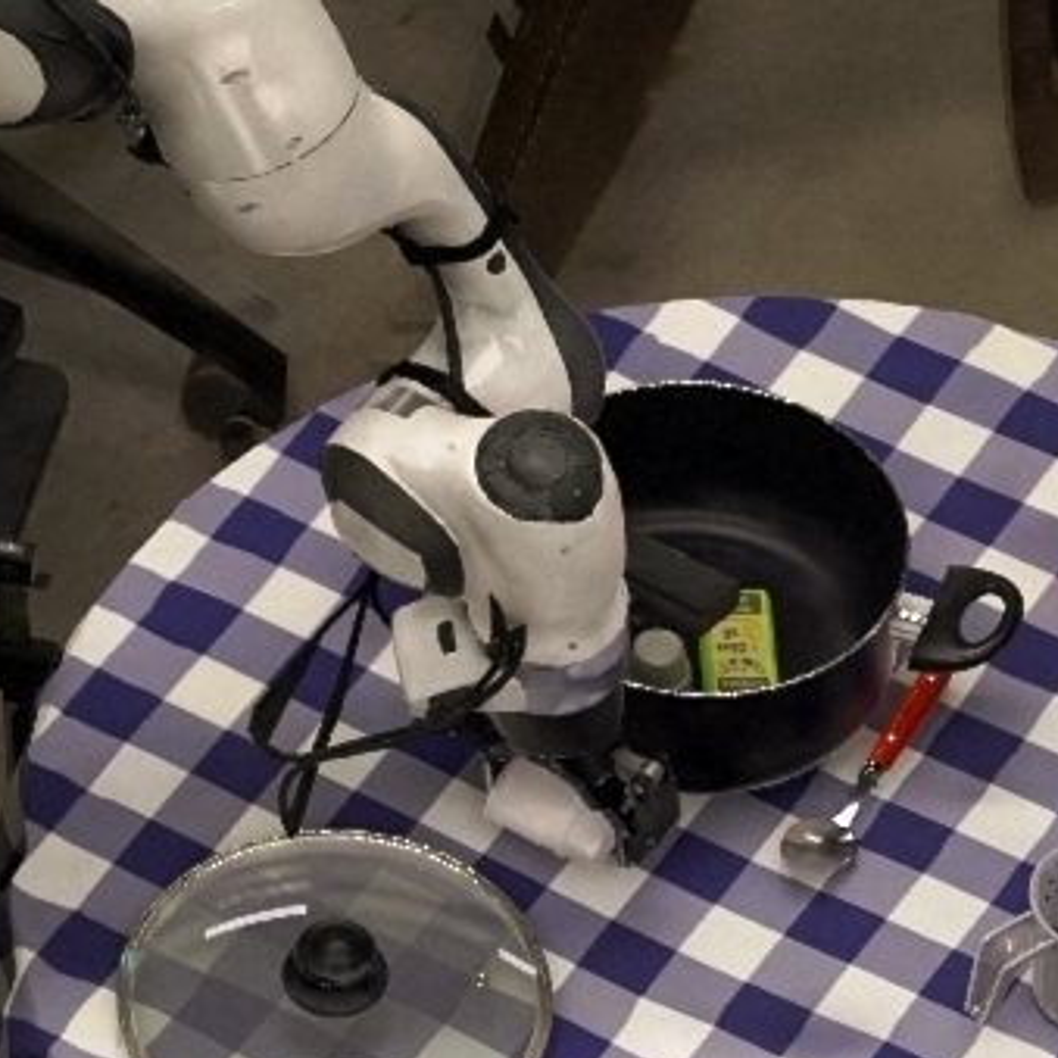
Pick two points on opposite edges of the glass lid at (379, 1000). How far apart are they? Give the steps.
Physical size ≈ 24.4 cm
Edges: (115, 1000), (551, 1000)
Size in the image = 551 − 115 = 436 px
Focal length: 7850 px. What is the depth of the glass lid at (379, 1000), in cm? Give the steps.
Depth = focal length × physical size ÷ size in the image = 7850 × 24.4 ÷ 436 = 439.3 cm
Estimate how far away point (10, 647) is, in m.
4.604
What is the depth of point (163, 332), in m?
5.618
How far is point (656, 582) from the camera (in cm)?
436.4
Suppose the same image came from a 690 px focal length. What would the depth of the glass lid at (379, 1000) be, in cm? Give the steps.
Depth = focal length × physical size ÷ size in the image = 690 × 24.4 ÷ 436 = 38.6 cm
